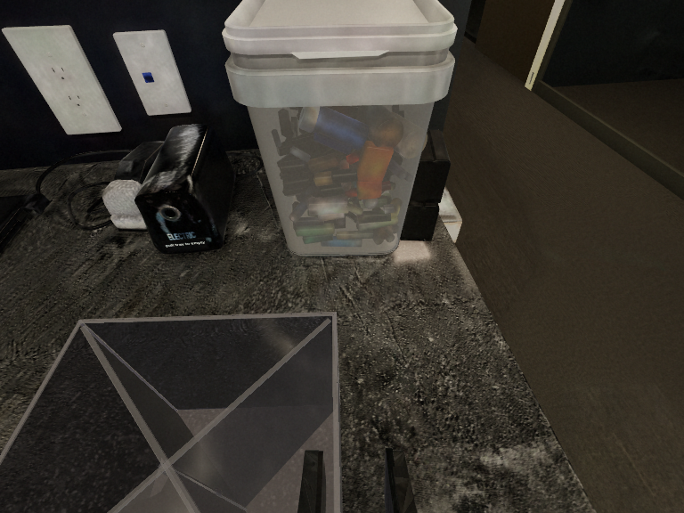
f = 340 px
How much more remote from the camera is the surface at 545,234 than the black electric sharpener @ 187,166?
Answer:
1297mm
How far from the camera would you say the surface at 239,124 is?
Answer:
587mm
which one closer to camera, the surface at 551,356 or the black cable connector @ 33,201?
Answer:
The black cable connector @ 33,201
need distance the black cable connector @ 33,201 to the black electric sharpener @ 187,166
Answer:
255mm
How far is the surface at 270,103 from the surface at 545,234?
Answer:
1794mm
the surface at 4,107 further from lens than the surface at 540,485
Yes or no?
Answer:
Yes
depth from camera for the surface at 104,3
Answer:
445mm
